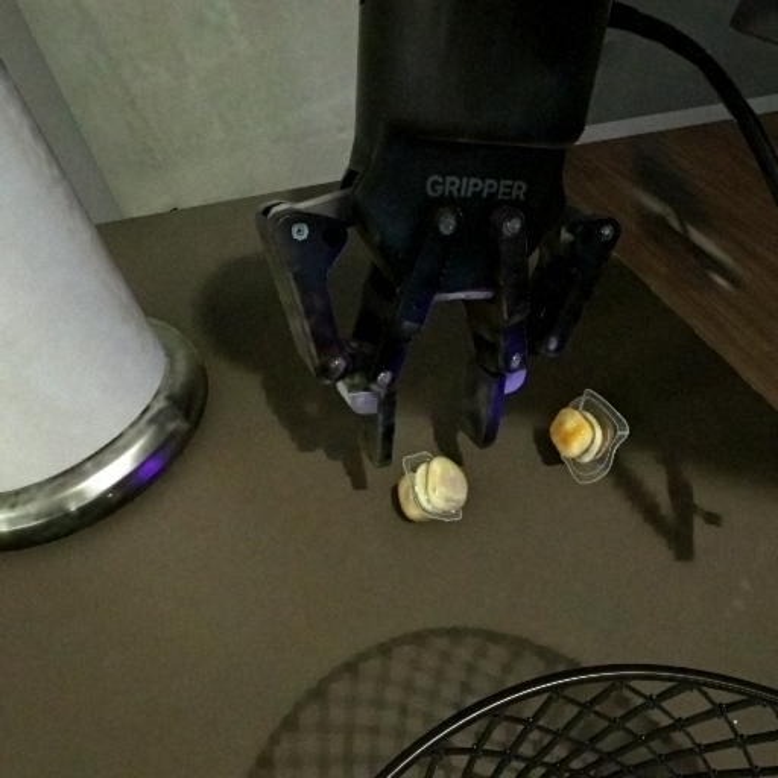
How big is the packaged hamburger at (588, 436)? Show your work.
Physical span ≈ 3.8 cm
Opposite edges: (564, 461), (616, 410)
Span in the image = √((616 − 564)² + (461 − 410)²) = 73 px
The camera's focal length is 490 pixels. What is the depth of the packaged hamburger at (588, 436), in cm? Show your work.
Depth = focal length × physical span / span in the image = 490 × 3.8 / 73 = 25.5 cm
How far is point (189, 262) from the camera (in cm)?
41.9
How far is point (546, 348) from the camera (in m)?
0.206
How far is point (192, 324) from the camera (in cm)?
36.2
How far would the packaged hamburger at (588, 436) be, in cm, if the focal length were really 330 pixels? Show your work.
Depth = focal length × physical span / span in the image = 330 × 3.8 / 73 = 17.2 cm
